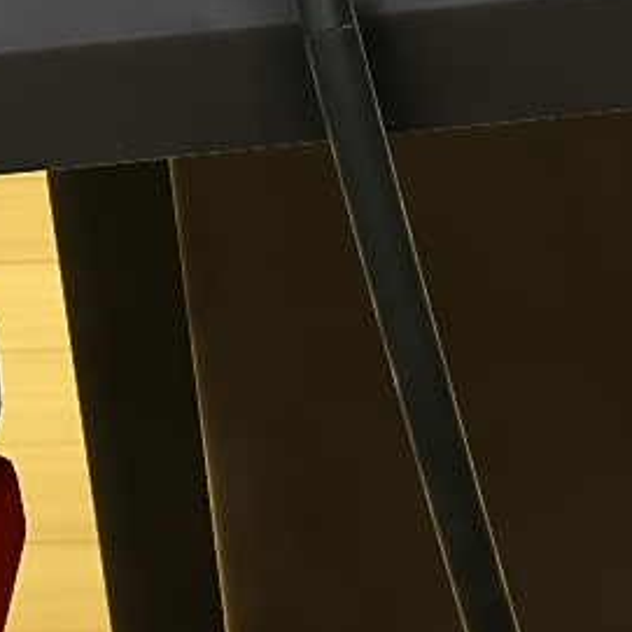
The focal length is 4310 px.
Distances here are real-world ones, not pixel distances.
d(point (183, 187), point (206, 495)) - 22.9 inches
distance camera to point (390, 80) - 16.8 inches
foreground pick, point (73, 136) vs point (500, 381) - point (73, 136)
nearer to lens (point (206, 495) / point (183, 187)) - point (183, 187)
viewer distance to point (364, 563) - 22.1 inches
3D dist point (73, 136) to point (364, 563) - 5.7 inches
